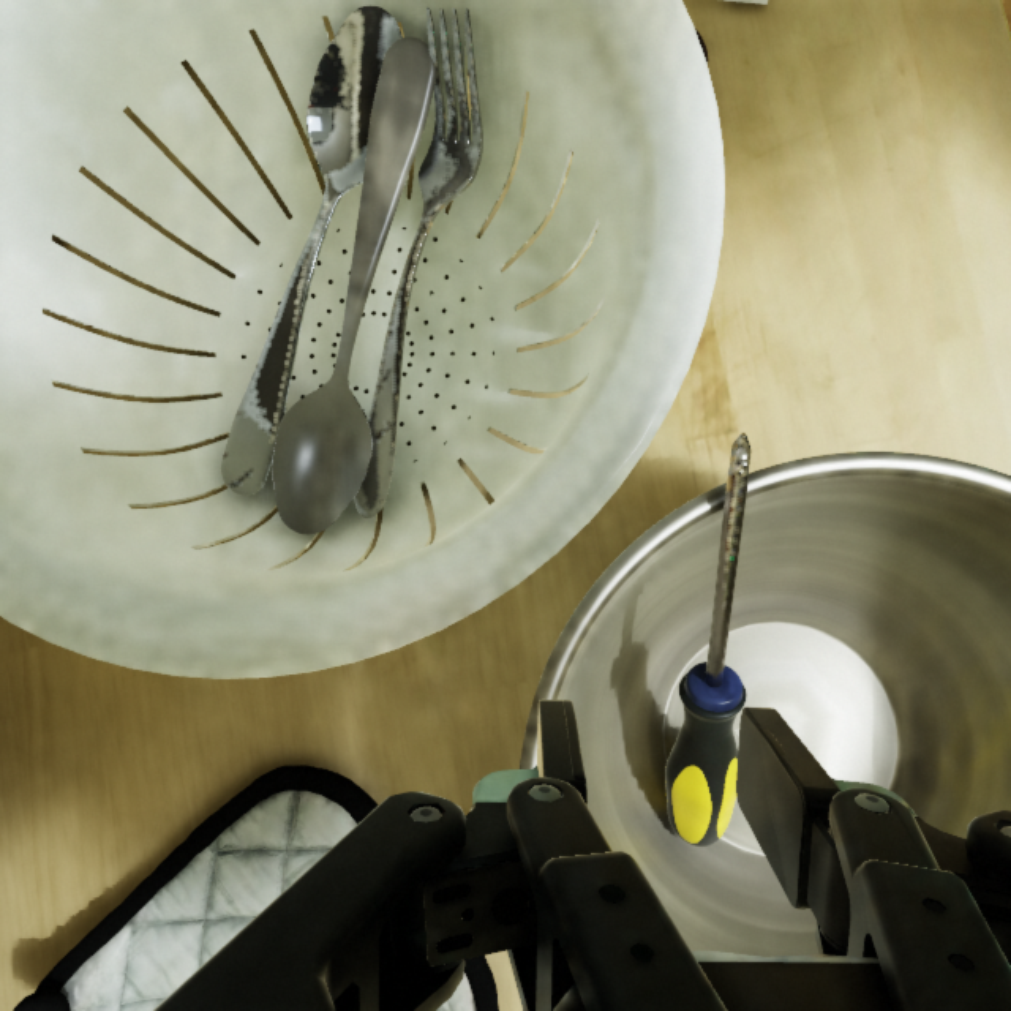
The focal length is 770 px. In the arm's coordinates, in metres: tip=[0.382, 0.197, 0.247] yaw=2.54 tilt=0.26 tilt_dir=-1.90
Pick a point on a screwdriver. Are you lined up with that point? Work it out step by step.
Screwdriver: pixel (686, 782)
Spot straight below the gripper: (611, 663)
Error right in the image ≈ 0.029 m
Error up in the image ≈ -0.043 m
Image right, in the arm's axes = (cos(yaw), sin(yaw)) = (cos(2.54), sin(2.54)) = (-0.824, 0.566)
Image up, in the arm's axes = (-sin(yaw), cos(yaw)) = (-0.566, -0.824)
Move = error right × image right + error up × image up = 0.029 × (-0.824, 0.566) + (-0.043) × (-0.566, -0.824) = (0.000, 0.052) m
Target = tip + move = (0.382, 0.197) + (0.000, 0.052) = (0.382, 0.249) m
Distance to move = √(0.000² + 0.052²) = 0.052 m
Lined up (within 0.02 m)? 0.052 ≥ 0.02, so no
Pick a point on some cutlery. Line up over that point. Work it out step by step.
Cutlery: pixel (240, 469)
Spot straight below the gripper: (611, 663)
Error right in the image ≈ -0.156 m
Error up in the image ≈ 0.077 m
Image right, in the arm's axes = (cos(yaw), sin(yaw)) = (cos(2.54), sin(2.54)) = (-0.824, 0.566)
Image up, in the arm's axes = (-sin(yaw), cos(yaw)) = (-0.566, -0.824)
Move = error right × image right + error up × image up = -0.156 × (-0.824, 0.566) + 0.077 × (-0.566, -0.824) = (0.085, -0.152) m
Target = tip + move = (0.382, 0.197) + (0.085, -0.152) = (0.467, 0.045) m
Distance to move = √(0.085² + (-0.152)²) = 0.174 m
Lined up before the move (within 0.02 m)? 0.174 ≥ 0.02, so no
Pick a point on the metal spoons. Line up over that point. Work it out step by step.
Metal spoons: pixel (329, 482)
Spot straight below the gripper: (611, 663)
Error right in the image ≈ -0.119 m
Error up in the image ≈ 0.073 m
Image right, in the arm's axes = (cos(yaw), sin(yaw)) = (cos(2.54), sin(2.54)) = (-0.824, 0.566)
Image up, in the arm's axes = (-sin(yaw), cos(yaw)) = (-0.566, -0.824)
Move = error right × image right + error up × image up = -0.119 × (-0.824, 0.566) + 0.073 × (-0.566, -0.824) = (0.057, -0.128) m
Target = tip + move = (0.382, 0.197) + (0.057, -0.128) = (0.439, 0.069) m
Distance to move = √(0.057² + (-0.128)²) = 0.140 m
Lined up before the move (within 0.02 m)? 0.140 ≥ 0.02, so no
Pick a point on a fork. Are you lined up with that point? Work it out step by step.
Fork: pixel (438, 182)
Spot straight below the gripper: (611, 663)
Error right in the image ≈ -0.070 m
Error up in the image ≈ 0.187 m
Image right, in the arm's axes = (cos(yaw), sin(yaw)) = (cos(2.54), sin(2.54)) = (-0.824, 0.566)
Image up, in the arm's axes = (-sin(yaw), cos(yaw)) = (-0.566, -0.824)
Move = error right × image right + error up × image up = -0.070 × (-0.824, 0.566) + 0.187 × (-0.566, -0.824) = (-0.048, -0.194) m
Target = tip + move = (0.382, 0.197) + (-0.048, -0.194) = (0.334, 0.003) m
Distance to move = √((-0.048)² + (-0.194)²) = 0.200 m
Lined up (within 0.02 m)? 0.200 ≥ 0.02, so no
